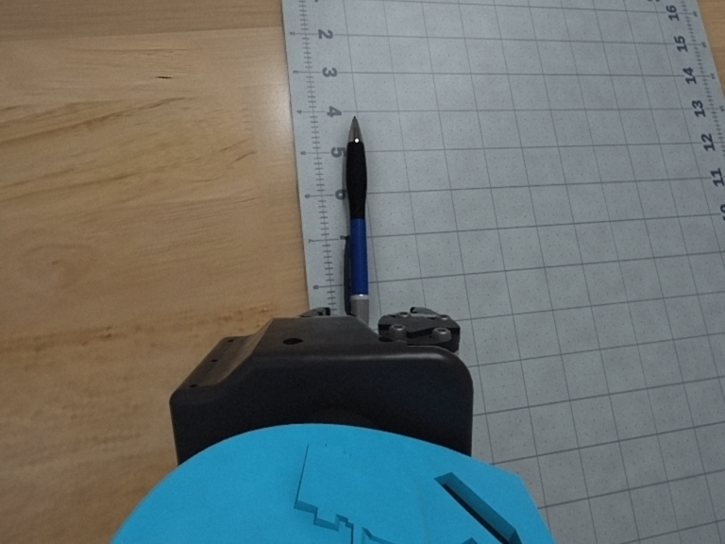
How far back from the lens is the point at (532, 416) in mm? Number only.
222

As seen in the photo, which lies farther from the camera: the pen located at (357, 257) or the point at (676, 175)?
point at (676, 175)

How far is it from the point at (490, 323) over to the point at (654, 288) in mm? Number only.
112

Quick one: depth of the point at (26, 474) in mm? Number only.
181

